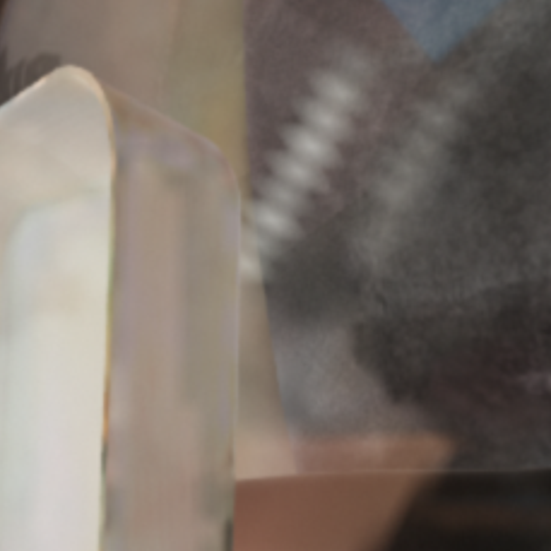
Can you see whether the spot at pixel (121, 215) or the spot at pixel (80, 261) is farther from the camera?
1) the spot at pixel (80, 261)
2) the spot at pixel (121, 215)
1
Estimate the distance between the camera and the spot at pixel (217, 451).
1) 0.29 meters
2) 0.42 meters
1
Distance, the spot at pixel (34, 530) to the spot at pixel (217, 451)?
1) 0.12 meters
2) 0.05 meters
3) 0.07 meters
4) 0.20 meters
4
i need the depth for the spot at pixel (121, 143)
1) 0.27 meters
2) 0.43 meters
1
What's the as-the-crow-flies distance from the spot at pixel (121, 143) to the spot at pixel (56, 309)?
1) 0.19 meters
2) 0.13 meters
1
